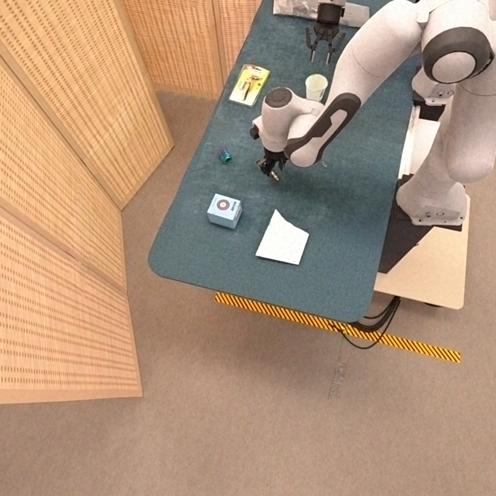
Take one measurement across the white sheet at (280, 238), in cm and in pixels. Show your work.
True size ≈ 13.3 cm
Endpoints: (265, 232), (303, 248)
Size in the image = sqrt((303 - 265)^2 + (248 - 232)^2) = 41 px
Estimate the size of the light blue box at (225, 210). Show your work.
True size ≈ 10.9 cm
Endpoints: (209, 206), (240, 215)
Size in the image = sqrt((240 - 209)^2 + (215 - 206)^2) = 32 px
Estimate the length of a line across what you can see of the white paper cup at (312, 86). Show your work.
True size ≈ 7.1 cm
Endpoints: (305, 84), (324, 89)
Size in the image = sqrt((324 - 305)^2 + (89 - 84)^2) = 20 px
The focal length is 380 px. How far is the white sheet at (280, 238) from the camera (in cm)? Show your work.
Depth = focal length * true size / size in the image = 380 * 13.3 / 41 = 123.3 cm
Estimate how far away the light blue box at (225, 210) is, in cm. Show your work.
Depth = focal length * true size / size in the image = 380 * 10.9 / 32 = 129.4 cm
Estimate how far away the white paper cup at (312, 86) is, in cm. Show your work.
Depth = focal length * true size / size in the image = 380 * 7.1 / 20 = 134.9 cm
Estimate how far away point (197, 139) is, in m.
2.290
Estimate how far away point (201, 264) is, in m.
1.208
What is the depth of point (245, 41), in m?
1.556
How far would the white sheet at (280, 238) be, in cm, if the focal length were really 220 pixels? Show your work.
Depth = focal length * true size / size in the image = 220 * 13.3 / 41 = 71.4 cm
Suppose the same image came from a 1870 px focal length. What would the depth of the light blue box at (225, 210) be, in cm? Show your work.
Depth = focal length * true size / size in the image = 1870 * 10.9 / 32 = 637.0 cm
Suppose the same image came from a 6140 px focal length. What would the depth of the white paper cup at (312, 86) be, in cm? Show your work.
Depth = focal length * true size / size in the image = 6140 * 7.1 / 20 = 2179.7 cm
